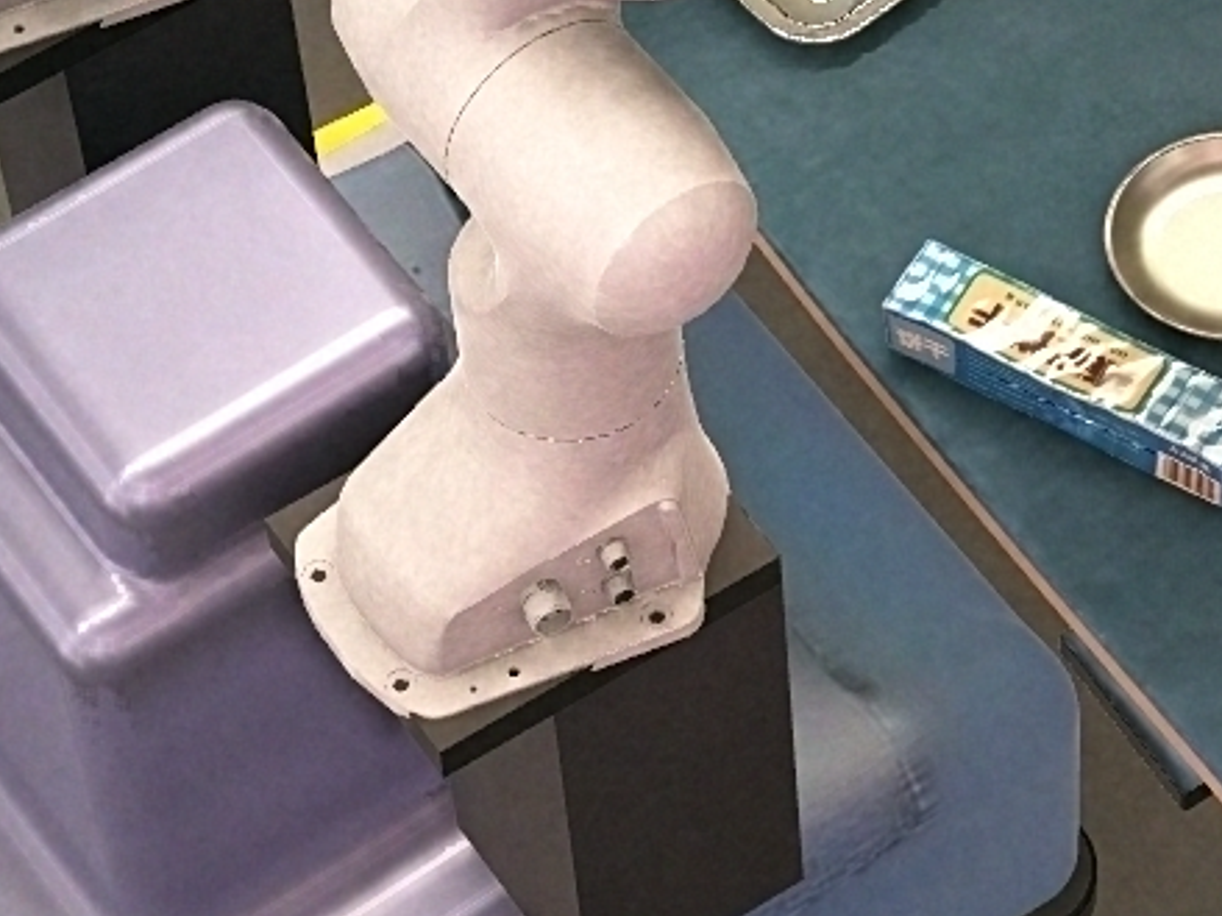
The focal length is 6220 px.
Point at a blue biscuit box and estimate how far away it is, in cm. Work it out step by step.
Location: (1215, 438)
Endpoints: (1053, 425), (1103, 323)
Span in pixels = √((1103 - 1053)² + (425 - 323)²) = 114 px
True span ≈ 6.1 cm
Depth = focal length · true span / span in pixels = 6220 · 6.1 / 114 = 332.8 cm
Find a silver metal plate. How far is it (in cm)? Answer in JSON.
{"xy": [1203, 246], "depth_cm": 330.2}
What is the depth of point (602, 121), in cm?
284.6
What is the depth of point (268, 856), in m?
3.455
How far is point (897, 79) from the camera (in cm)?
336.9
